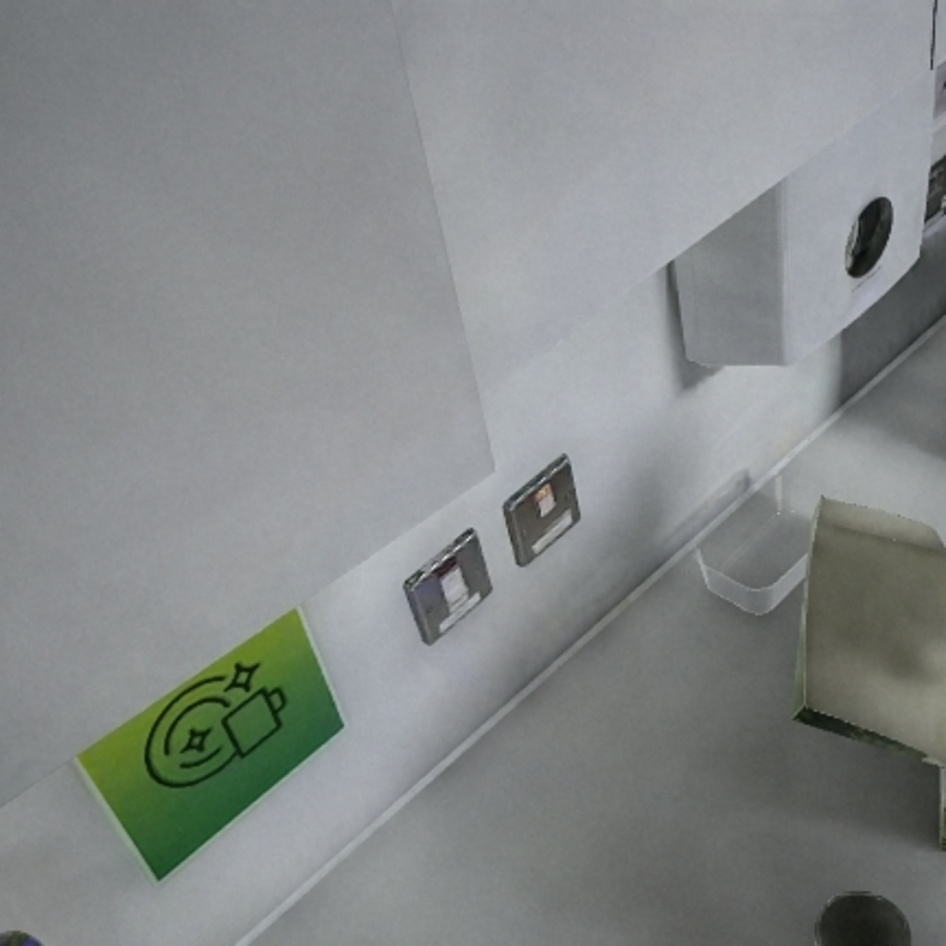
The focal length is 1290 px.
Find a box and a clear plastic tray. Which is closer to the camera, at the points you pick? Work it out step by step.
Box: at (881, 690), depth ≈ 110.1 cm
Clear plastic tray: at (743, 559), depth ≈ 143.0 cm
Comparison: 110.1 < 143.0
Closer: box
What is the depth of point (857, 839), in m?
1.156
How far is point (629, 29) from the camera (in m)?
0.638
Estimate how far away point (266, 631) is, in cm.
103.8
